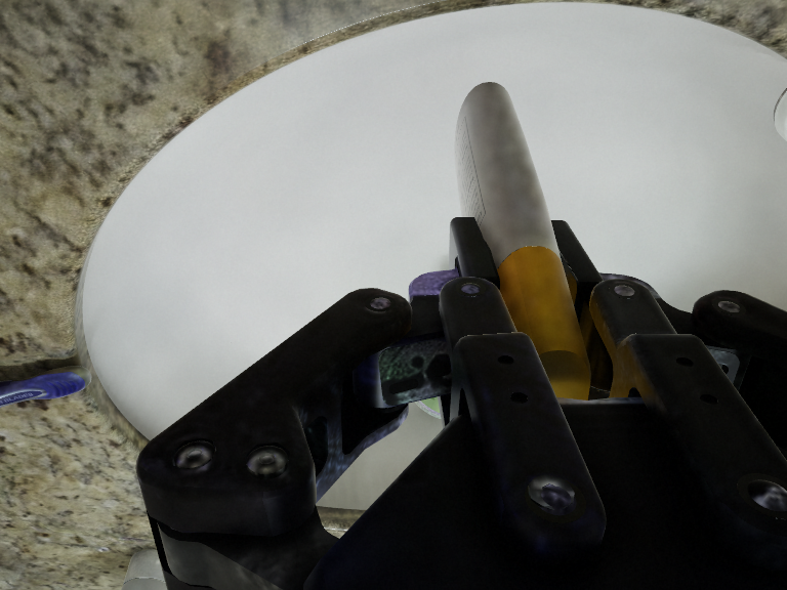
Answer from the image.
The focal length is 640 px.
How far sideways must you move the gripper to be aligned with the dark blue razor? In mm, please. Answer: 214 to the left
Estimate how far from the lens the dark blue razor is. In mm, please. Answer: 335
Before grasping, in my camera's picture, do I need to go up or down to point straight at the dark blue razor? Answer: down
